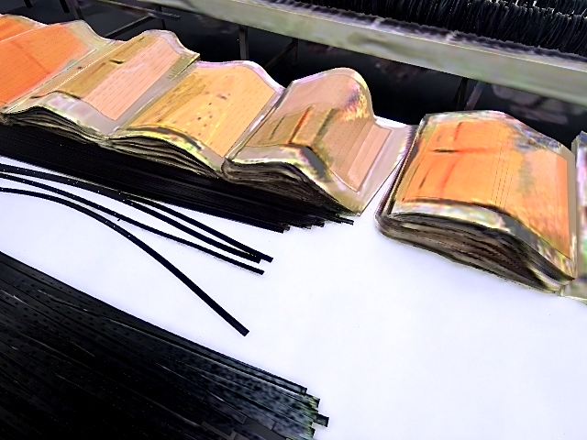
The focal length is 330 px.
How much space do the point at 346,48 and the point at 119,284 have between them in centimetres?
164.5

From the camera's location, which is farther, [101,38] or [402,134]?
[101,38]

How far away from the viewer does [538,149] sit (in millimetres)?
894

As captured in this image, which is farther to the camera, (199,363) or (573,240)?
(573,240)

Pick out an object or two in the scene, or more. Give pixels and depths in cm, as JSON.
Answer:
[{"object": "black strap", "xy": [226, 238], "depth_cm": 74.2}, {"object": "black straps", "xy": [236, 415], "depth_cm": 51.4}]

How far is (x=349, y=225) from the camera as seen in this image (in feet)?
2.585

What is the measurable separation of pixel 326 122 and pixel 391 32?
3.500 feet

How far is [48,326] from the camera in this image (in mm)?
587

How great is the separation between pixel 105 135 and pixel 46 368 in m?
0.644

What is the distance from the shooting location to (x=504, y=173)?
30.83 inches

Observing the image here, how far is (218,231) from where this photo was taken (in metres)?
0.758

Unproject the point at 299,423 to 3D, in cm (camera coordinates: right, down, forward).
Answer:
(0.9, 31.1, 51.2)

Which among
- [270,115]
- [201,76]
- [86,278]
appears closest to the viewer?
[86,278]

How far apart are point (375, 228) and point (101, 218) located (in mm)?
633

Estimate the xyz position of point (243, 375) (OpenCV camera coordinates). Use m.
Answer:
(-0.083, 0.258, 0.554)

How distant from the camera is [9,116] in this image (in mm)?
956

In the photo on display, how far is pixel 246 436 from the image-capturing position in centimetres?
49.7

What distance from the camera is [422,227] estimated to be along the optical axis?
0.721 metres
